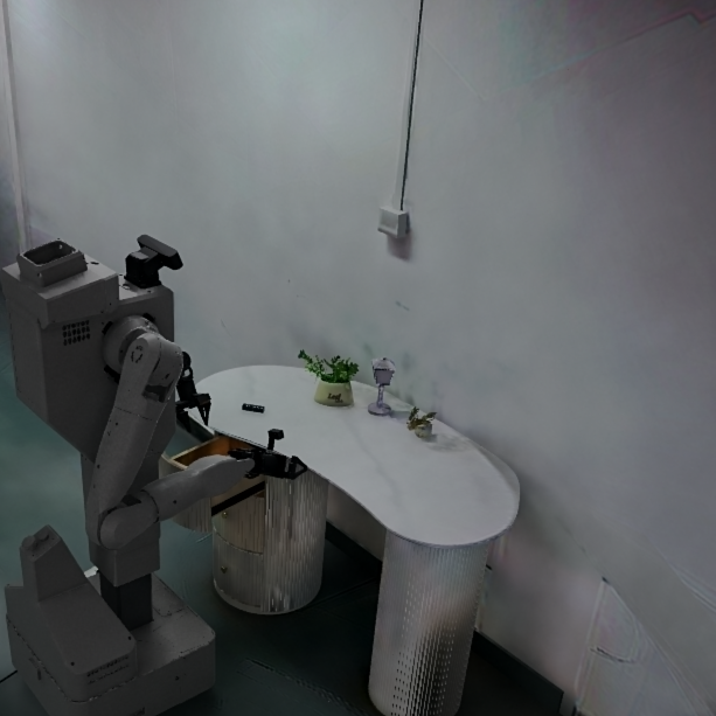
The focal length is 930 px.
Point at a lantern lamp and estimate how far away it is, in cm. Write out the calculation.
Position in the image: (386, 367)
Edges: (379, 416), (384, 357)
Apparent size = sqrt((384 - 379)**2 + (416 - 357)**2) = 59 px
Actual size ~ 19.8 cm
Distance = focal length * actual size / apparent size = 930 * 19.8 / 59 = 312.1 cm
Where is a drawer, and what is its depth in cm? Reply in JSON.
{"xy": [233, 572], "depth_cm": 327.4}
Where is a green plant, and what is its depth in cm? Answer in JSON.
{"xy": [327, 391], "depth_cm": 307.1}
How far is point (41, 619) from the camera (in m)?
2.610
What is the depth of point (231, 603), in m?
3.354
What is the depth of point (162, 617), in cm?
292.3
